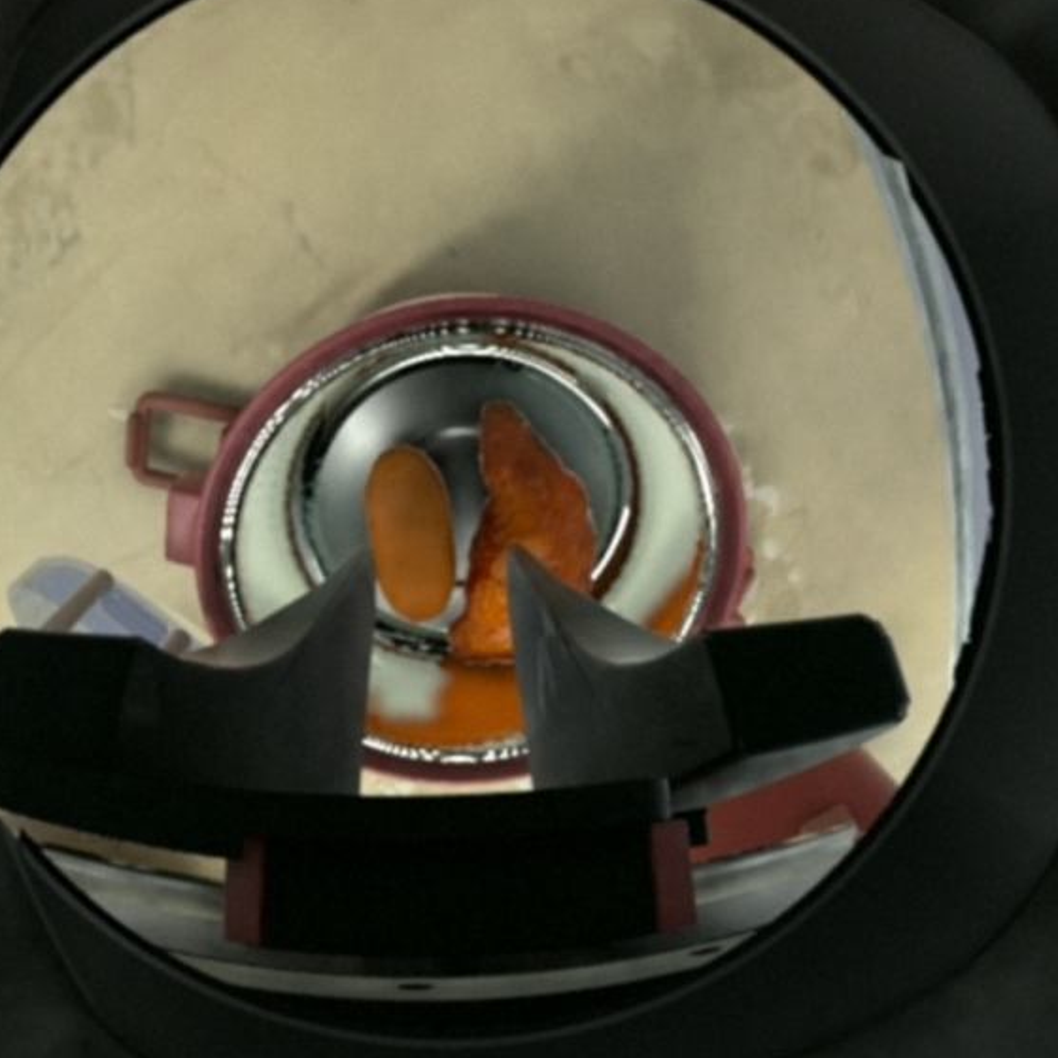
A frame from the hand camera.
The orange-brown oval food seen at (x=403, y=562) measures 1.0 inches across.
